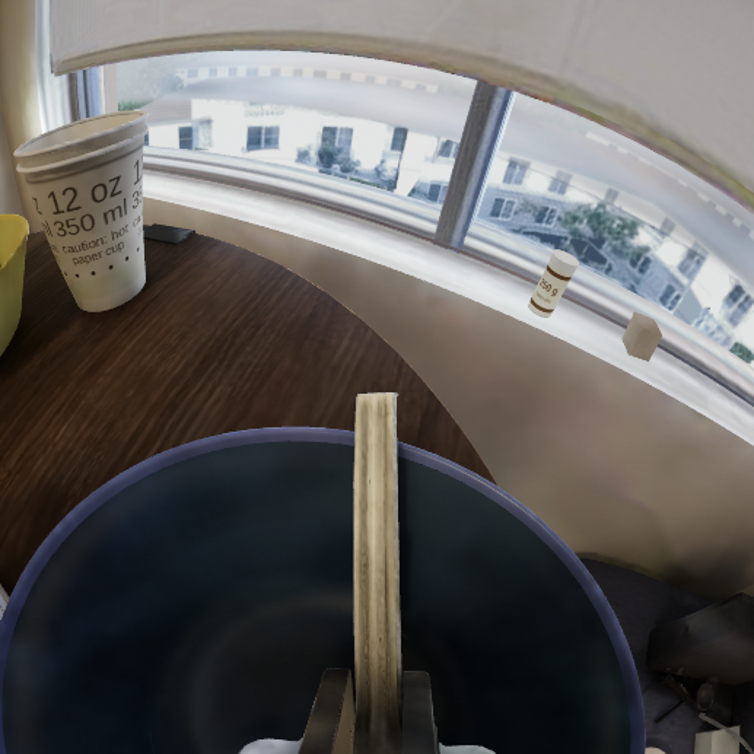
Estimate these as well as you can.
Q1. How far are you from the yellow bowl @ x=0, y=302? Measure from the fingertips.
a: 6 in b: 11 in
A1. b

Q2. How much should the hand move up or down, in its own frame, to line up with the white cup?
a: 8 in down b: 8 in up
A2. b

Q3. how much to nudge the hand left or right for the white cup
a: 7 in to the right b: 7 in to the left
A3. b

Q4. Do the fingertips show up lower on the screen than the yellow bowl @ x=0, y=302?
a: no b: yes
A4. b

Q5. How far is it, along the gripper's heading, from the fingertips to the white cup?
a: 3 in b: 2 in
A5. b

